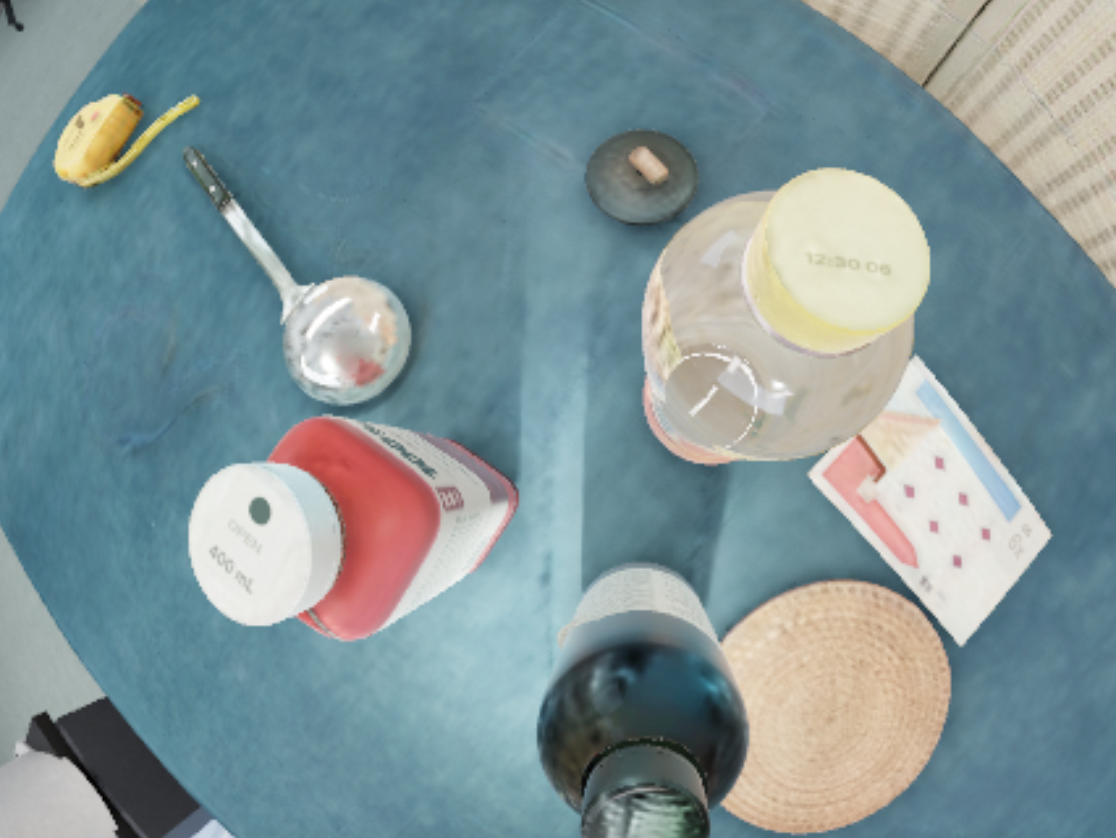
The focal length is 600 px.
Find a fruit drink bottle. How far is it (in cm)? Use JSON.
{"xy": [711, 378], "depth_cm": 12.2}
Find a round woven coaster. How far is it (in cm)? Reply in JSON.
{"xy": [821, 745], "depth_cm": 30.7}
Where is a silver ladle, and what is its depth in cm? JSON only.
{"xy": [357, 328], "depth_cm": 26.6}
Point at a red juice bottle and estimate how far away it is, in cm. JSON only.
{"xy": [436, 519], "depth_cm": 17.1}
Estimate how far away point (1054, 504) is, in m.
0.306
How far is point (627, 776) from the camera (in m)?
0.120
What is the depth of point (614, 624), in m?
0.185
